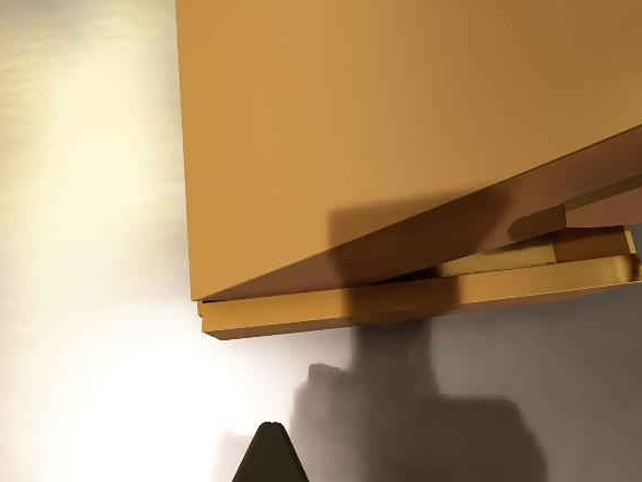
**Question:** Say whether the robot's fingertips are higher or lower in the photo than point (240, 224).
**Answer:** Lower.

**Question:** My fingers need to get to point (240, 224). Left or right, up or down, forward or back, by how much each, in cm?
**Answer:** Left: 0.8 centimetres; up: 3.7 centimetres; forward: 3.5 centimetres.

